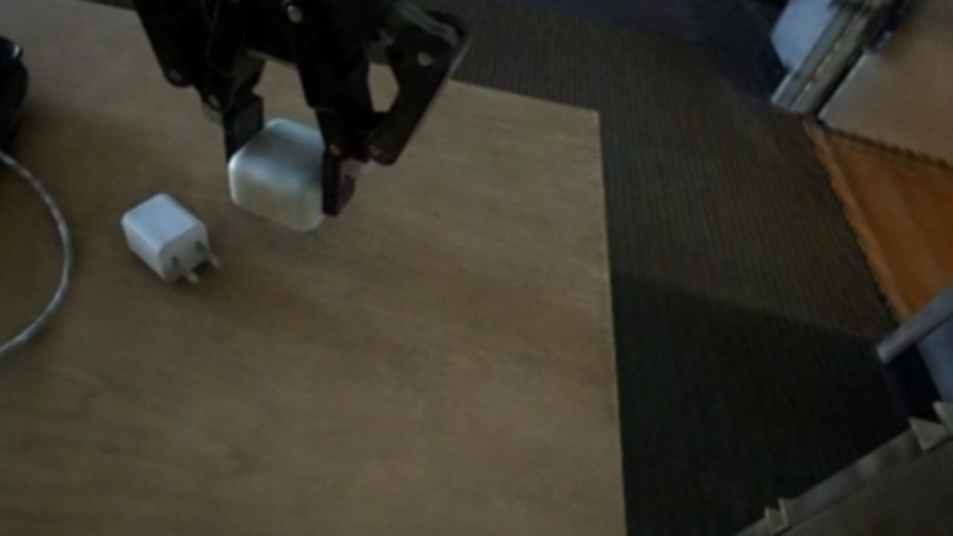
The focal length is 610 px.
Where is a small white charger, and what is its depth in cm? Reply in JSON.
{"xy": [174, 252], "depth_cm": 27.3}
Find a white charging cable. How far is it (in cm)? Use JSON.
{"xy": [66, 278], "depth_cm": 27.5}
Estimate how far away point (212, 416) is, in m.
0.242
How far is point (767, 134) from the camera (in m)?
1.820
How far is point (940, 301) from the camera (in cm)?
115.8
